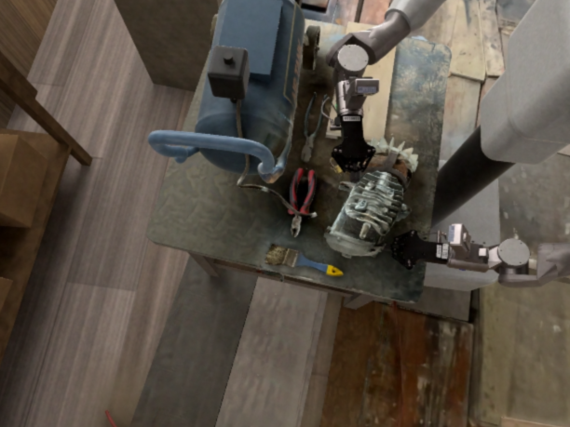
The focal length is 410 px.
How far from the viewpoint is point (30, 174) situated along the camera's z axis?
5.021 ft

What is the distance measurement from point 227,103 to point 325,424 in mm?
1289

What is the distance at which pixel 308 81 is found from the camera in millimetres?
1194

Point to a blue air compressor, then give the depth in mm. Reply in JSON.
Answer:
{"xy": [249, 29], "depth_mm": 877}

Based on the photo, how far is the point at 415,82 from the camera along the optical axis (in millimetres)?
1198

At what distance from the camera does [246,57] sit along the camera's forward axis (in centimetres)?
73.9

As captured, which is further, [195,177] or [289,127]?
[195,177]

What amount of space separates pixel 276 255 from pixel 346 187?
24.5cm

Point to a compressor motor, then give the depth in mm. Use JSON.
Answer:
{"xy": [365, 224], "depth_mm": 795}

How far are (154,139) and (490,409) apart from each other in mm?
1660

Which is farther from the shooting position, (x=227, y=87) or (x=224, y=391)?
(x=224, y=391)

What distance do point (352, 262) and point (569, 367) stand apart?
50.28 inches

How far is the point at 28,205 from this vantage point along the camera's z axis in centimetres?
153.0

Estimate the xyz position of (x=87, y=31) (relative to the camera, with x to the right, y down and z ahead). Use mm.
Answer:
(-1033, -952, 2116)

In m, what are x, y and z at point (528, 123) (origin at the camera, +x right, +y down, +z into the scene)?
(0.440, -0.163, 0.740)

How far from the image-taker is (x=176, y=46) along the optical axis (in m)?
1.707

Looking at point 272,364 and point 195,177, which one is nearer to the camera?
point 195,177

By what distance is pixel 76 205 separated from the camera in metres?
1.797

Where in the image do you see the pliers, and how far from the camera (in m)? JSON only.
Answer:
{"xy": [306, 157], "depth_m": 1.102}

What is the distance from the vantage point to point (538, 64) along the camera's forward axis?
27.84 inches
